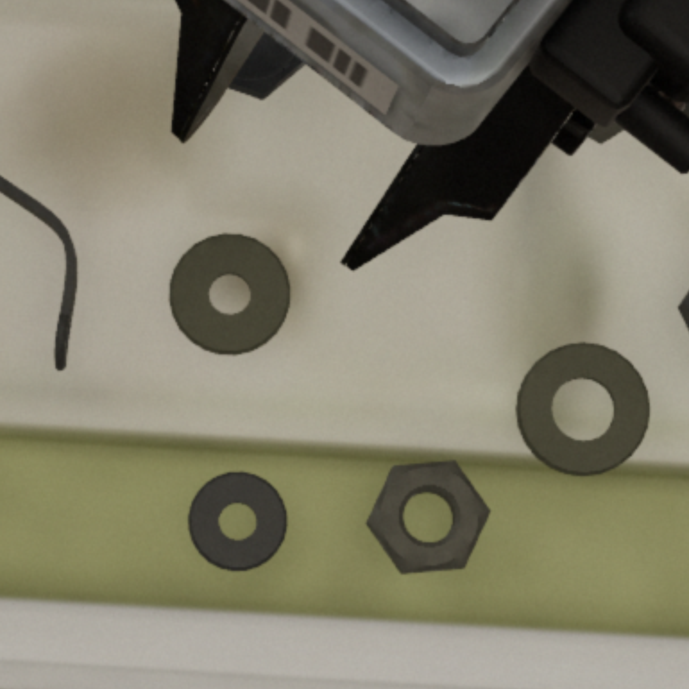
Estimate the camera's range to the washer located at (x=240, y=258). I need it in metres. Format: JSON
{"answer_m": 0.531}
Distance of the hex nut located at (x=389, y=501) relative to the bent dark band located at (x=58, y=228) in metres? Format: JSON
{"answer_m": 0.056}
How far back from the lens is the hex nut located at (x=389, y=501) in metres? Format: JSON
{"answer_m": 0.527}
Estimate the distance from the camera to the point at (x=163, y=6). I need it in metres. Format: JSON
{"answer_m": 0.536}
